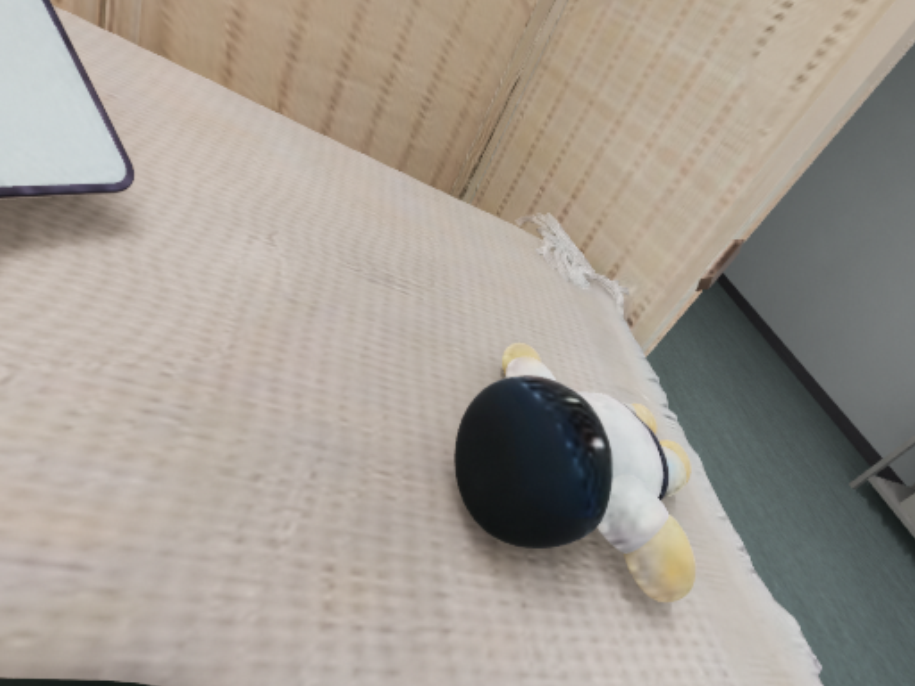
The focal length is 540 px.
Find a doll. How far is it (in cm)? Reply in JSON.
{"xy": [596, 456], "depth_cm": 24.1}
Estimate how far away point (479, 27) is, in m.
0.710
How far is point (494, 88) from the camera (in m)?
0.792
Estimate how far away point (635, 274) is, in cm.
61.2
